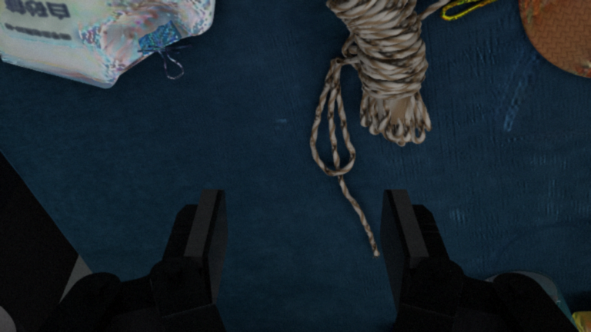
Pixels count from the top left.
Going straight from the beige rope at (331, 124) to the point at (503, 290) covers 29.9 centimeters.
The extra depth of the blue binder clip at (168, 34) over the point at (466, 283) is 21.8 centimeters.
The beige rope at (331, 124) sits 43.4 centimeters from the camera.
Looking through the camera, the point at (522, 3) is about 36.7 centimeters away.
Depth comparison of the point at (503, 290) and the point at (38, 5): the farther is the point at (38, 5).
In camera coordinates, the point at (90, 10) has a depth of 34.8 centimeters.
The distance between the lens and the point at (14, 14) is 35.4 centimeters.
